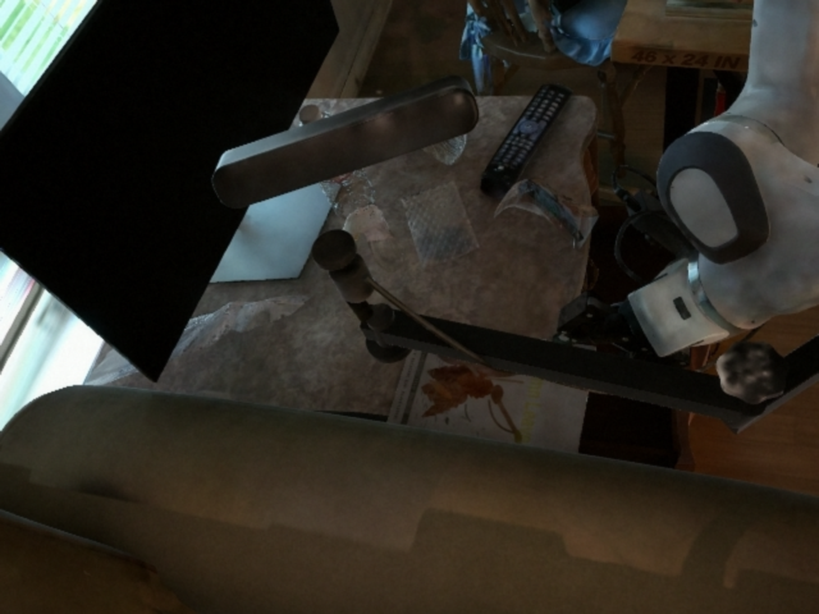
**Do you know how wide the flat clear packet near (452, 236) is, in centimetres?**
Approximately 8.2 centimetres.

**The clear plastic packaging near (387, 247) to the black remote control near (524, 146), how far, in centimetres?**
Somewhere around 24.1 centimetres.

